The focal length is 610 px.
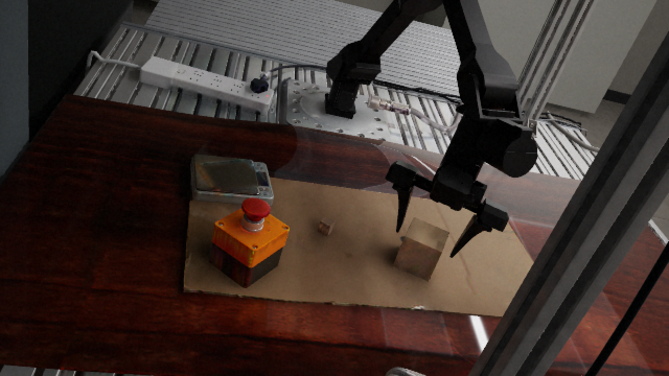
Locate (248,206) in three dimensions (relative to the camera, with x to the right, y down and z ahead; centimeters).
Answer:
(-11.1, 2.4, 78.3)

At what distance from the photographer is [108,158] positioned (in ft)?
3.189

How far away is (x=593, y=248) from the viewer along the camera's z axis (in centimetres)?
33.5

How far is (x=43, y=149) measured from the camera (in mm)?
945

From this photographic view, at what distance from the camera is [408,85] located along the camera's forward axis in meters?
1.865

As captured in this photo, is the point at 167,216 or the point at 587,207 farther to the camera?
the point at 167,216

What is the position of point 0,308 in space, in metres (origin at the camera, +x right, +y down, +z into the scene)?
(-0.376, 0.136, 0.684)

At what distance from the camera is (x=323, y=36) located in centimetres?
203.1

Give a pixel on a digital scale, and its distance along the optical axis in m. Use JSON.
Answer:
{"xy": [209, 172], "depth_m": 0.966}

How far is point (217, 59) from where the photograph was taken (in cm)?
140.4

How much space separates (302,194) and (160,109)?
340 mm

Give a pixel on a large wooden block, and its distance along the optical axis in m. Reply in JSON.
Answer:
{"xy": [420, 262], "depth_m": 0.909}

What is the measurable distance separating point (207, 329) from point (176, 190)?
286 mm

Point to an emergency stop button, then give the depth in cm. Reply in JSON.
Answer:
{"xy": [248, 245], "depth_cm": 77.2}

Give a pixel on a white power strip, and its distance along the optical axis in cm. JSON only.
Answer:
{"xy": [187, 78], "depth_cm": 121.4}

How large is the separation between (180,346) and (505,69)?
1.858ft

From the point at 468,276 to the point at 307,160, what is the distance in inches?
14.31

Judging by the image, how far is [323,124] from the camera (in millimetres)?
1234

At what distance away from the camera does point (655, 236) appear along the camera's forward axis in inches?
49.16

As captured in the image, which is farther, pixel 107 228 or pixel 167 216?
pixel 167 216

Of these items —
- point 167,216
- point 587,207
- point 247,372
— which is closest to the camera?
point 587,207
